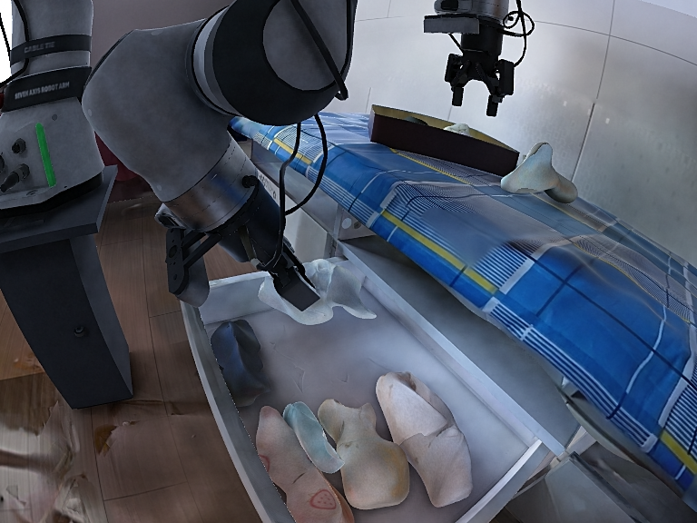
Of the spot at (462, 24) and the pale turquoise folded cloth seen at (315, 448), the one with the larger depth is the spot at (462, 24).
Between the spot at (497, 499) and the spot at (369, 203), the object deeper in the scene is the spot at (369, 203).
The distance of the spot at (217, 310) from the pale turquoise folded cloth seen at (315, 448) is about 27 centimetres.
